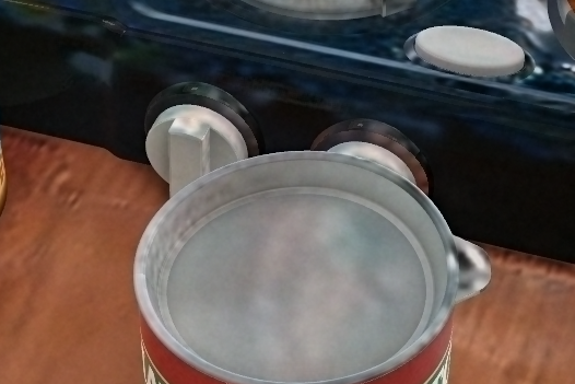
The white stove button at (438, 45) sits 480 millimeters from the camera.
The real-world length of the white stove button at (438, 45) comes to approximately 30 millimeters.
